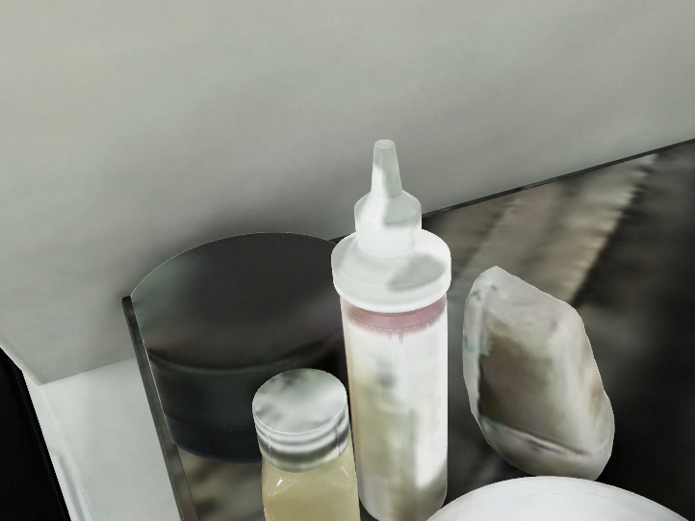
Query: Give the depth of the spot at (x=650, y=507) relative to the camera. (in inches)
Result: around 11.0 inches
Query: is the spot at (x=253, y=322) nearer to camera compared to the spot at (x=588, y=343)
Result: nope
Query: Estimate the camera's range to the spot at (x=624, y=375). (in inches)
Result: around 15.3 inches
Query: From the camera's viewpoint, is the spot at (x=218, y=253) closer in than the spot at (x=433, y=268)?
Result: nope
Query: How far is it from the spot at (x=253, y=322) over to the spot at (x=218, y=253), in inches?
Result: around 3.0 inches
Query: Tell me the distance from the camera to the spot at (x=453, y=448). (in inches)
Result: around 13.9 inches
